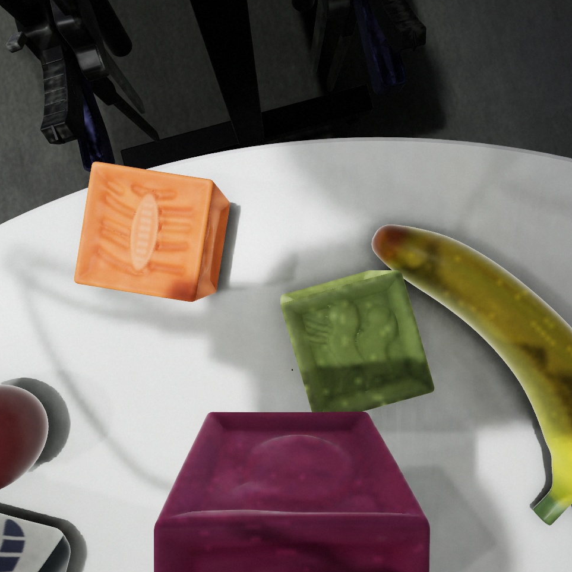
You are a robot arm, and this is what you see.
<question>what depth is the orange cube at x=163, y=254 at
Give it in millimetres.</question>
<answer>160 millimeters</answer>
<question>What's the length of the vector from the light green cube at x=345, y=348 to the orange cube at x=163, y=254 in millimetres?</question>
<answer>89 millimeters</answer>
<question>How far away from the viewer does the light green cube at x=345, y=348 sit in millimetres?</question>
<answer>161 millimeters</answer>
<question>how far away is the spot at pixel x=543, y=506 from the camera in this shot
Give it in millimetres.</question>
<answer>214 millimeters</answer>
